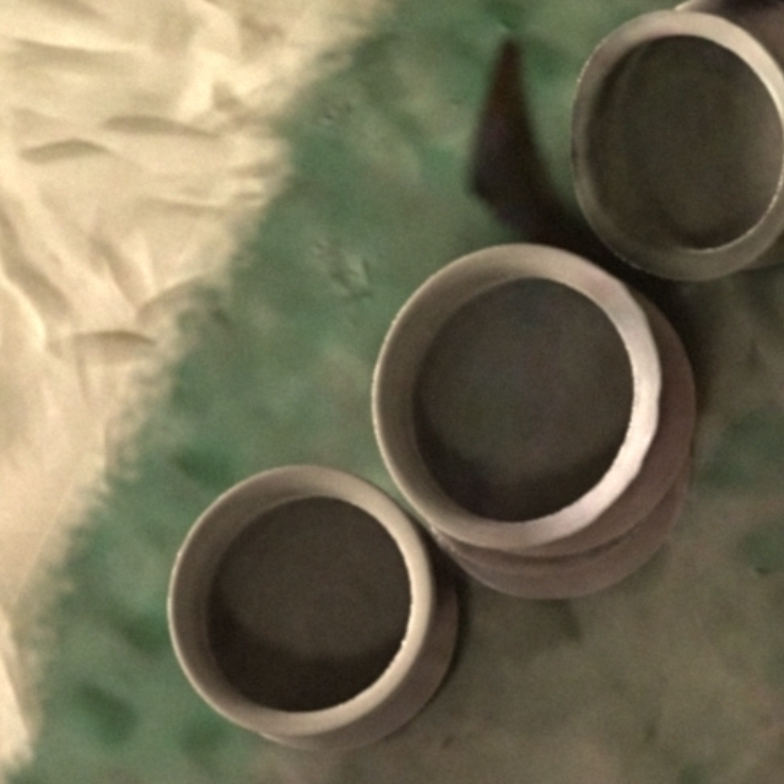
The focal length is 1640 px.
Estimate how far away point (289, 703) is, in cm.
112.0
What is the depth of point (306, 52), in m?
1.28
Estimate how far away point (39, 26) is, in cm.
136.4
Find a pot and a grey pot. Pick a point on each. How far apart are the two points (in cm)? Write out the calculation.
Pot: pixel (326, 591), depth ≈ 114.9 cm
Grey pot: pixel (667, 177), depth ≈ 114.7 cm
Offset in the image plane ≈ 37.6 cm
Depth offset = 114.9 - 114.7 = 0.2 cm
Straight-line distance = √(offset in the image plane² + depth offset²) = √(37.6² + 0.2²) = 37.6 cm
